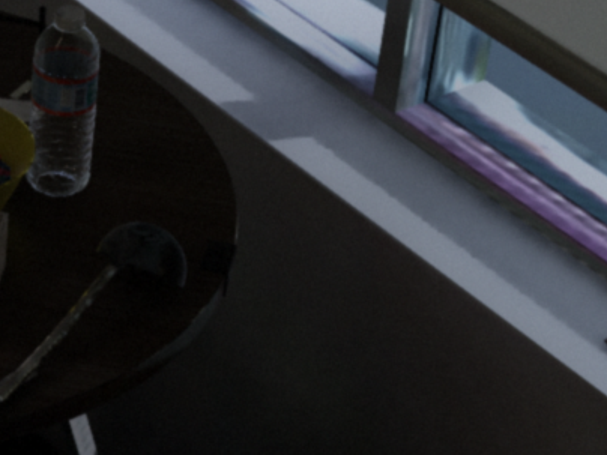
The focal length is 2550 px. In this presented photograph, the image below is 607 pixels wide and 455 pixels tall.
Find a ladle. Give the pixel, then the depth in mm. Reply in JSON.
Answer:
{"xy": [144, 253], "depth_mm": 2345}

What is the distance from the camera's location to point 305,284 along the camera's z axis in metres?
3.03

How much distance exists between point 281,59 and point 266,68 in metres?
0.03

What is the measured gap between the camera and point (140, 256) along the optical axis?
2344 mm

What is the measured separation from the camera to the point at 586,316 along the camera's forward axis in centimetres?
278.8

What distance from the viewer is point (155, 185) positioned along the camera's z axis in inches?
100.53

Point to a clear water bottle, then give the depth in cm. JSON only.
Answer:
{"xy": [56, 155], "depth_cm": 248.0}

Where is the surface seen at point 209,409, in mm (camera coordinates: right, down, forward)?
(-121, 234, 3273)

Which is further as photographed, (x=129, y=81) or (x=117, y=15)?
(x=117, y=15)

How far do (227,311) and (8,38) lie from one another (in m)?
0.57

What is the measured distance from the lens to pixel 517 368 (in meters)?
2.77

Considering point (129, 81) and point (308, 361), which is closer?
point (129, 81)

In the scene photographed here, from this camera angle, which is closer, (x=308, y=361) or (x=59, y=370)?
(x=59, y=370)

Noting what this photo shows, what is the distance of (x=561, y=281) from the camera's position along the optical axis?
283.6 centimetres

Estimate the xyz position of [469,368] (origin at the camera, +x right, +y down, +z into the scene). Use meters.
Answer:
(0.184, 0.157, 2.834)

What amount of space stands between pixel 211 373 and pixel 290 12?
46.9cm

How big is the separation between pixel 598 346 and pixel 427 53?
47.2 cm

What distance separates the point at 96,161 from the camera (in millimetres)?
2577

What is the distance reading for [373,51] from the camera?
10.369 feet
